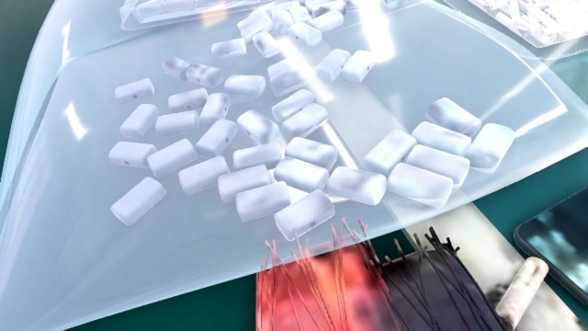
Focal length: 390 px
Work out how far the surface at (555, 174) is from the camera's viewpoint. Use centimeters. 22.0 cm
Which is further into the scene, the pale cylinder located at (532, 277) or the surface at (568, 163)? the surface at (568, 163)
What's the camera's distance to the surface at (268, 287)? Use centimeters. 18.0 cm
